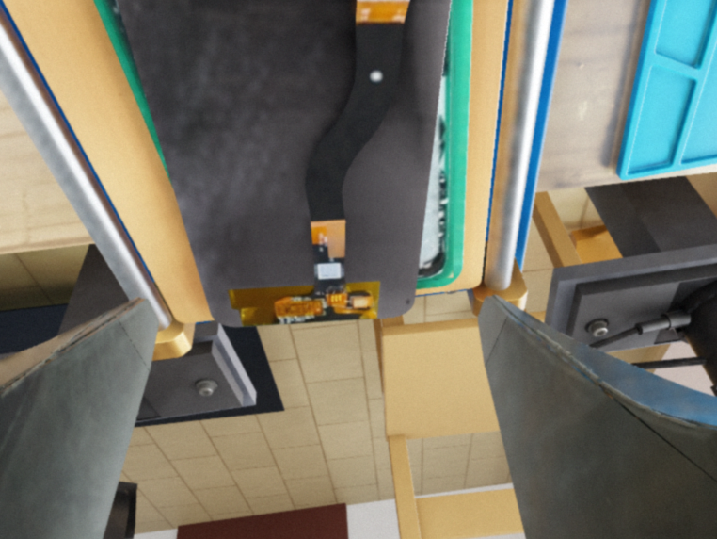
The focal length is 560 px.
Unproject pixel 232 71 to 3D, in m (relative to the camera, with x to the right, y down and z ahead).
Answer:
(-0.030, -0.047, 0.134)

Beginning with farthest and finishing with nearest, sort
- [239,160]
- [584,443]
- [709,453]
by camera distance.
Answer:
[239,160] → [584,443] → [709,453]

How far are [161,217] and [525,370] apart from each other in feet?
0.381

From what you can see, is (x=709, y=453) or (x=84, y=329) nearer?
(x=709, y=453)

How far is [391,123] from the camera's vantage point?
14.8 centimetres

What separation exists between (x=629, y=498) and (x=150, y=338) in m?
0.113

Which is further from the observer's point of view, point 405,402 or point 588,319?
point 405,402

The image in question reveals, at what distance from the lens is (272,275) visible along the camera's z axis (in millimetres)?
187

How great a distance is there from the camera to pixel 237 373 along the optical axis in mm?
423

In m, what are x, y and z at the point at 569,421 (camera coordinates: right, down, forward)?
(0.036, 0.026, 0.097)

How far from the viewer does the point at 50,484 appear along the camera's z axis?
100mm

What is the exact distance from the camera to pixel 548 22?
0.456 ft

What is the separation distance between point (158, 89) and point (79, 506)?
0.093m

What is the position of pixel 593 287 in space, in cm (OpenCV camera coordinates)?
(15.6, 1.2, 37.4)

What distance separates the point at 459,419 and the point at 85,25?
1.265 meters

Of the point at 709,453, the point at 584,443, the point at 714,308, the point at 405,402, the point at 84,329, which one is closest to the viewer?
the point at 709,453

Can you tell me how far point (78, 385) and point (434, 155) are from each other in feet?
0.346

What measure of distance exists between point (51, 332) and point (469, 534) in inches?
50.30

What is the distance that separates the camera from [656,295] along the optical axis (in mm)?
377

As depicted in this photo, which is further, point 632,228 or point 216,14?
point 632,228

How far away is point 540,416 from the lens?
0.360 feet

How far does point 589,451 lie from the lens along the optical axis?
90 millimetres

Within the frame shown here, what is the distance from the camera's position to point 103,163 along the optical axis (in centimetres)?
15.7
